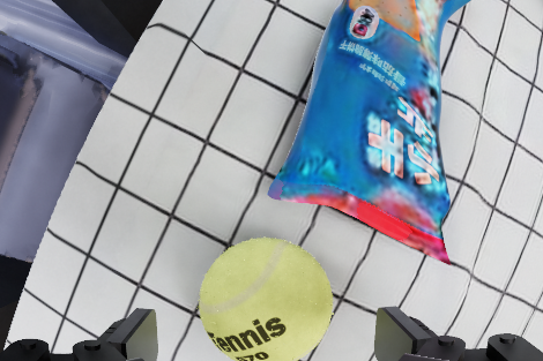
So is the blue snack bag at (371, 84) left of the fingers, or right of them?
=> Right.
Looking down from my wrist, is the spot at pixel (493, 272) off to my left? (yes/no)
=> no
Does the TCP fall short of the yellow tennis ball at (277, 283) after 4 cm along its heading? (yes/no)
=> no
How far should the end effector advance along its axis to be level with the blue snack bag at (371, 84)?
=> 2.8 cm or so.
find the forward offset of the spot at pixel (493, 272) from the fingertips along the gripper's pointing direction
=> Approx. 7.7 cm.
